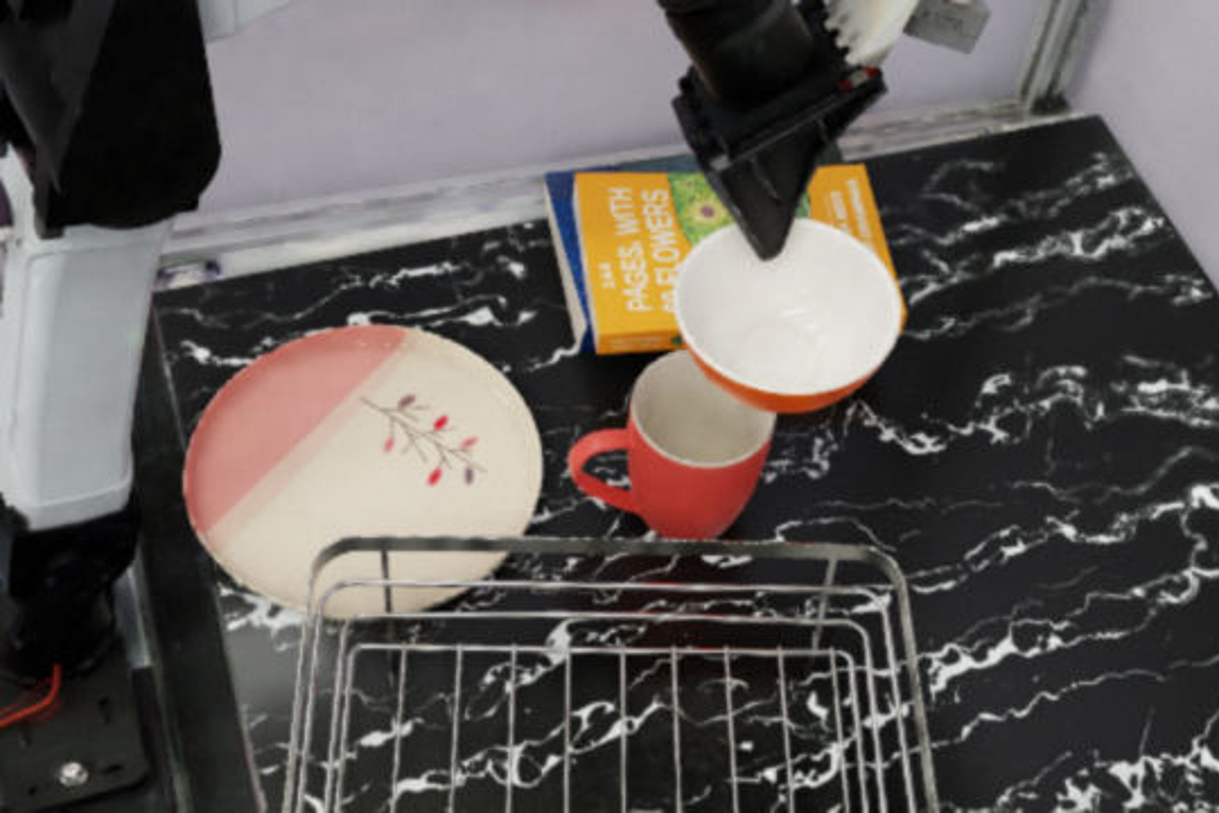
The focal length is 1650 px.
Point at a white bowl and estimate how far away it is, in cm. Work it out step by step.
Location: (766, 317)
Endpoints: (677, 327), (900, 304)
Size in pixels = √((900 - 677)² + (327 - 304)²) = 224 px
Physical size ≈ 11.7 cm
Depth = focal length × physical size / size in pixels = 1650 × 11.7 / 224 = 86.2 cm
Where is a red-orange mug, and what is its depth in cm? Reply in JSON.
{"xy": [714, 479], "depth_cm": 91.5}
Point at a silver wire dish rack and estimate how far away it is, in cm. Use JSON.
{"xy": [497, 540], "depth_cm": 85.1}
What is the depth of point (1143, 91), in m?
1.221
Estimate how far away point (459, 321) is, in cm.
107.4
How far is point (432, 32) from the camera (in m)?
1.071
